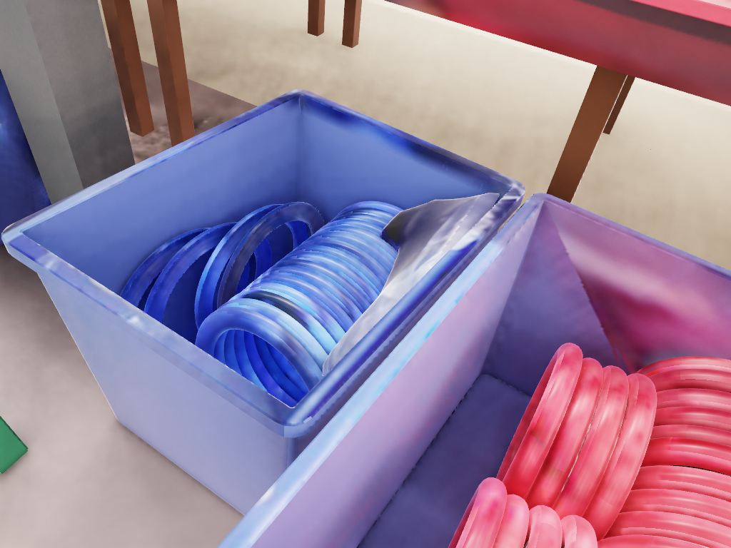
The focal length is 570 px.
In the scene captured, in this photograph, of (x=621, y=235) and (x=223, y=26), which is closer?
(x=621, y=235)

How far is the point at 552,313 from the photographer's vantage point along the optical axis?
3.252ft

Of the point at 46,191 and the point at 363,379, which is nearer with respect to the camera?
the point at 363,379

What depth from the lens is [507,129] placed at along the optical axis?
1.891 m

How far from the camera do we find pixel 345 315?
2.841ft

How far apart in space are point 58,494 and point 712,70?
1128 mm

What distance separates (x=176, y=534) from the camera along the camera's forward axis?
89.6 centimetres

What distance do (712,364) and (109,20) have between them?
5.010 ft

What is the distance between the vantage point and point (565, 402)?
0.773 m

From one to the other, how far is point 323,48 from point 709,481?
196.3cm

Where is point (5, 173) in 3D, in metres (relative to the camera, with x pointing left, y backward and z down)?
(0.779, -1.224, -0.219)

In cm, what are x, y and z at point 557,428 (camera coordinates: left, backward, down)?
(-26.0, -76.5, 20.9)

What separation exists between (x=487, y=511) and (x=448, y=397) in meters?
0.326

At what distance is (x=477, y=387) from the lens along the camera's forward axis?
114.0 centimetres

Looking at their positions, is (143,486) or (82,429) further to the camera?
(82,429)

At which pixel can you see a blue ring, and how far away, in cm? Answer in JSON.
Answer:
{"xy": [204, 243], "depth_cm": 96.4}

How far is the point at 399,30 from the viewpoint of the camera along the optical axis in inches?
94.25

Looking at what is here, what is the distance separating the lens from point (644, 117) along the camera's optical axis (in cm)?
204.5
